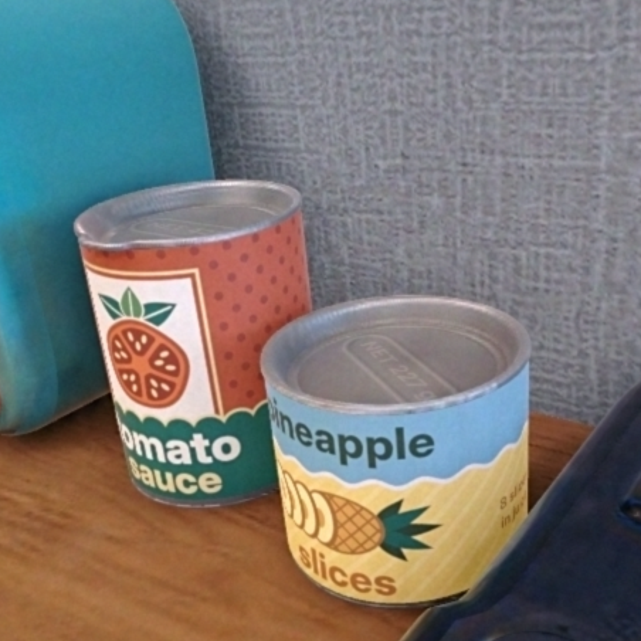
Input: If you stretched a string from pixel [365, 502] straight to the tomato sauce can seen at [221, 302], how long would it be in millimetres? Answer in a sentence.
Output: I get 68 millimeters.
Input: What's the spatial distance between pixel [583, 529] and pixel [309, 206] in millimetres? Tell me briefly.
Output: Looks like 192 millimeters.
Input: Along the viewing direction, how far away is the tomato sauce can seen at [221, 302] in millimetres? Tell me briefly.
Output: Depth: 214 millimeters.
Input: Which object, pixel [309, 206] or pixel [9, 155], has more distance to the camera? Answer in a sentence.
Output: It's pixel [309, 206].
Input: Measure the straight-line distance from pixel [573, 43] to pixel [628, 446]. (in millimetres) Tell me briefly.
Output: About 121 millimeters.
Input: Compute the depth of pixel [19, 92] in camera coordinates. (in millimetres) Answer in a sentence.
Output: That's 241 millimeters.
